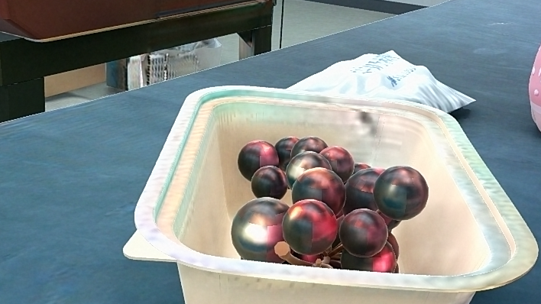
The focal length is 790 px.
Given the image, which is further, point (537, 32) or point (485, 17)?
point (485, 17)

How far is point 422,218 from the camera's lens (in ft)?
1.111

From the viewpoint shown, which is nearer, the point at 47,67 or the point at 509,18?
the point at 509,18

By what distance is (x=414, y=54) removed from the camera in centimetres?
76.3

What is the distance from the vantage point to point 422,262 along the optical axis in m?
0.320

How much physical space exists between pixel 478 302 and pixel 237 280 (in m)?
0.134

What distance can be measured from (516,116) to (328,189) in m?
0.340

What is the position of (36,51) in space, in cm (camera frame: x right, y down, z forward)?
(-35.1, -15.1, 119.5)

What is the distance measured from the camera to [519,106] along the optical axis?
61.2 centimetres

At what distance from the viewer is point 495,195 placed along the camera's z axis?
11.38 inches

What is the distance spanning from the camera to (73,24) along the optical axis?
1200 millimetres

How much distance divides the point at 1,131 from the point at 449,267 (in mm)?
326

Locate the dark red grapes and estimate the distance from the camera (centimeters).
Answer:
(328,205), 29.1 centimeters

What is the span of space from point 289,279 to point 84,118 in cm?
34.0

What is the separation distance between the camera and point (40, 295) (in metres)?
0.323

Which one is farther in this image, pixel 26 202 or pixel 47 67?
pixel 47 67

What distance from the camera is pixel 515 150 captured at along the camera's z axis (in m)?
0.516

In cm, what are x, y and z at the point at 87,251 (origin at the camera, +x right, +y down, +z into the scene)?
(-8.3, 4.5, 36.0)
